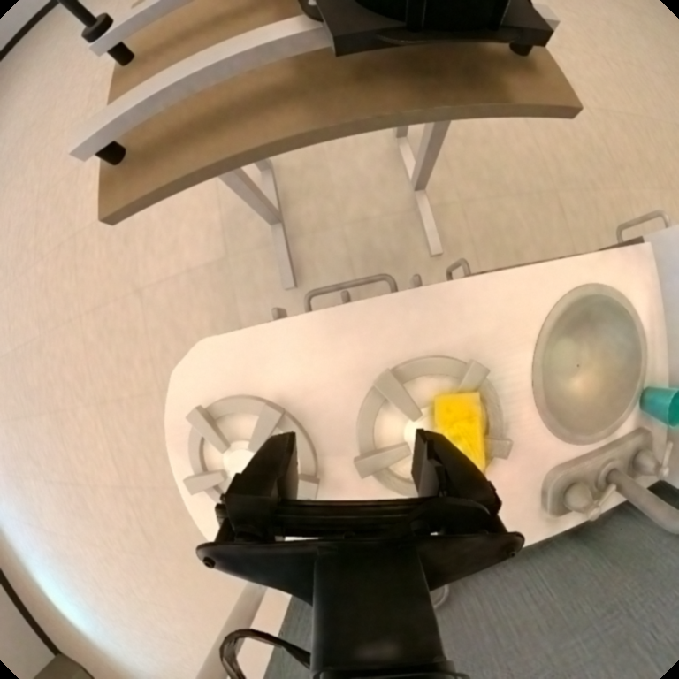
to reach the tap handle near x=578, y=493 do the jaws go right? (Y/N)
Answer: Y
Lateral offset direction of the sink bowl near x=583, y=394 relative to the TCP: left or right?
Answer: right
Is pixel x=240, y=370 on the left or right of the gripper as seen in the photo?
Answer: left
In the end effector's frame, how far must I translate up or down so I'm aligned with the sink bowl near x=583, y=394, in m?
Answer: down by 0.045 metres
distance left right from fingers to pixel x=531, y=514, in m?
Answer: right by 0.192 metres
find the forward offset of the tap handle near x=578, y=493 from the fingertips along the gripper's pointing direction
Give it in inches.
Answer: around 2.3 inches
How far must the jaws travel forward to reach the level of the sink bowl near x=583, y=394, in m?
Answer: around 0.145 metres
